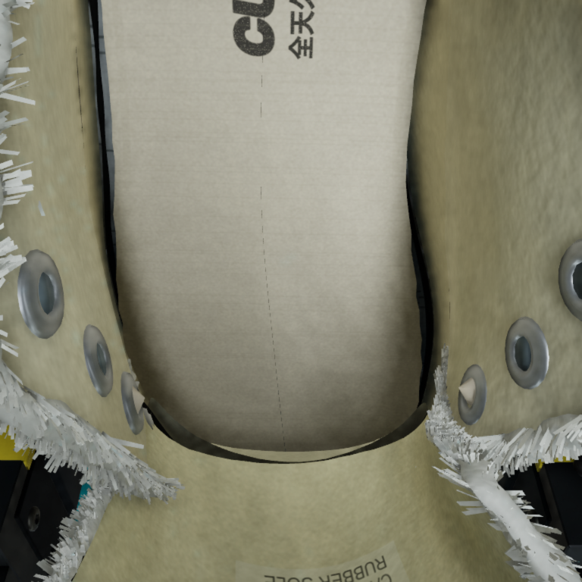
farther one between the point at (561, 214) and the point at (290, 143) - the point at (290, 143)
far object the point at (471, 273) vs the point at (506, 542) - the point at (471, 273)
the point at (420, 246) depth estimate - 0.176m
